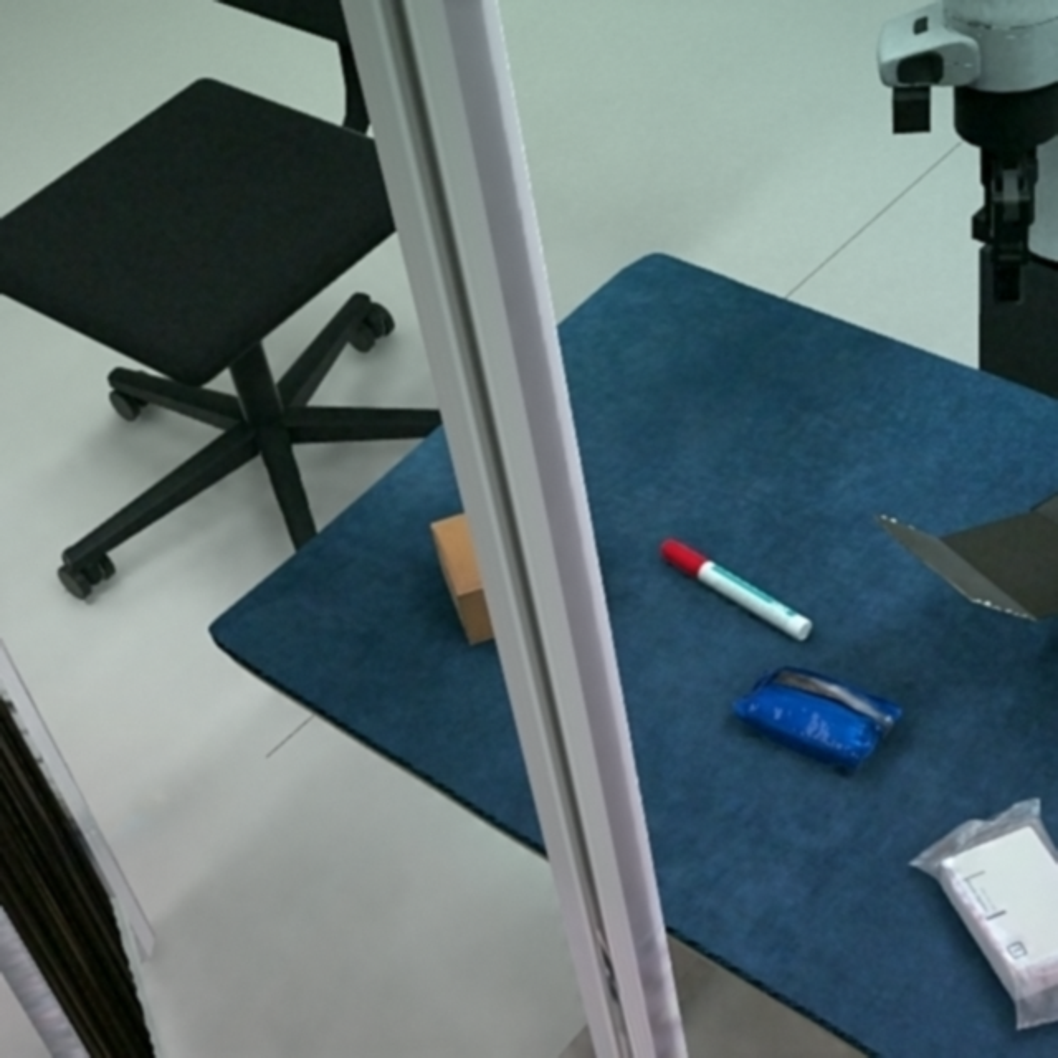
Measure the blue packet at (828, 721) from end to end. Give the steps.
Physical span ≈ 10.3 cm
Endpoints: (752, 690), (876, 740)
Apparent span = √((876 − 752)² + (740 − 690)²) = 134 px
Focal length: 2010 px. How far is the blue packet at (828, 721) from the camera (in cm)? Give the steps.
Depth = focal length × physical span / apparent span = 2010 × 10.3 / 134 = 154.5 cm
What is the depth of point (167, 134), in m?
2.662
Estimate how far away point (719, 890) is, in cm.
141.7
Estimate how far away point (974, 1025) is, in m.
1.313
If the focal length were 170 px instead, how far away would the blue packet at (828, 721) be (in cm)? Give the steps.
Depth = focal length × physical span / apparent span = 170 × 10.3 / 134 = 13.1 cm
